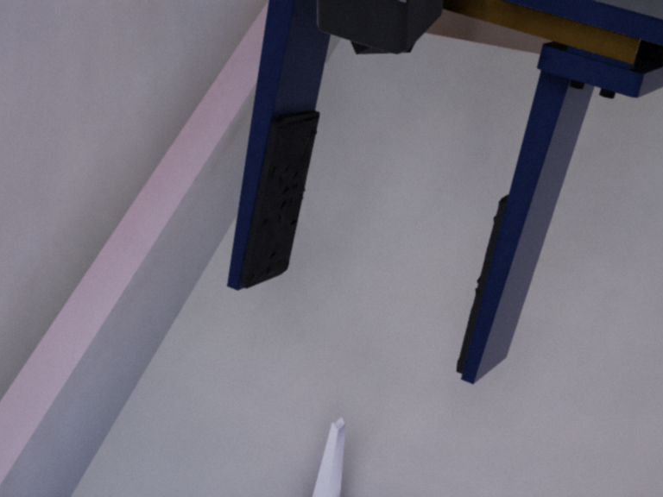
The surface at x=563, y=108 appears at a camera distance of 341 millimetres.
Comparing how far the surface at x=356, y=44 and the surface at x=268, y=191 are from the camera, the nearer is the surface at x=356, y=44.
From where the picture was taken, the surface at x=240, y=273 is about 393 millimetres away.
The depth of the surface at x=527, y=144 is 345 millimetres.
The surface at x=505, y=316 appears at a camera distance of 369 millimetres.
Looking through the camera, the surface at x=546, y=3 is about 326 millimetres away.
